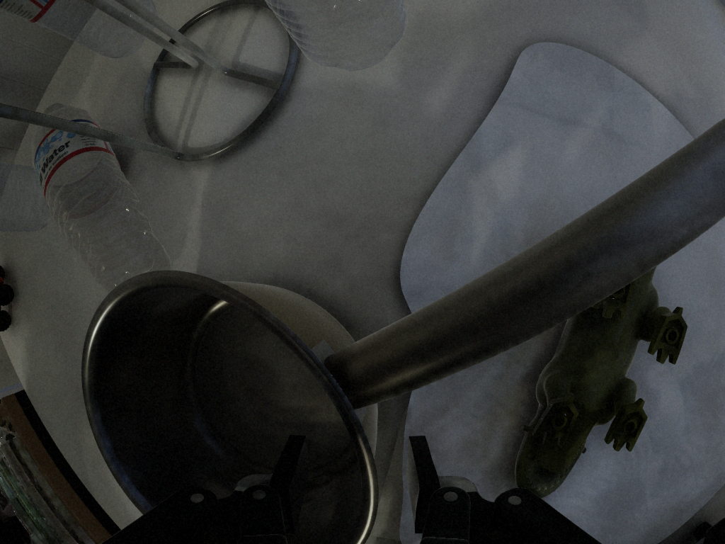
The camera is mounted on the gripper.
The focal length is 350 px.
Operator: How far is it from the fingertips to the spot at [245, 382], in metres? Just the number.
Robot: 0.092
Operator: Fingertips: closer than 0.04 m to the spot at [320, 287]?
Robot: no
Operator: How would you describe where the spot at [331, 76] is, relative to the fingers, on all three gripper axes, in metres?
Robot: left: 0.015 / up: 0.185 / forward: 0.058
